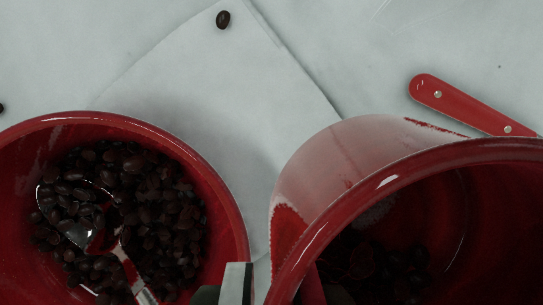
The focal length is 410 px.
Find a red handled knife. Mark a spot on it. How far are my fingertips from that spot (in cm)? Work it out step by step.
Where the fingertips would meet: at (270, 300), depth ≈ 10.0 cm
Red handled knife: at (492, 121), depth ≈ 25.1 cm
Ahead = object depth - fingertip depth = 25.1 - 10.0 = 15.1 cm
Right of the fingertips ≈ 13.9 cm
Down from the fingertips ≈ -4.4 cm
Total distance = √(ahead² + right² + down²) = √(15.1² + 13.9² + (-4.4)²) = 21.0 cm
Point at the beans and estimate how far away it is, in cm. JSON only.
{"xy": [180, 253], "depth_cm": 25.6}
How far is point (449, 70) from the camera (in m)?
0.257
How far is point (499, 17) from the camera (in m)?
0.252
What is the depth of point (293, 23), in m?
0.252
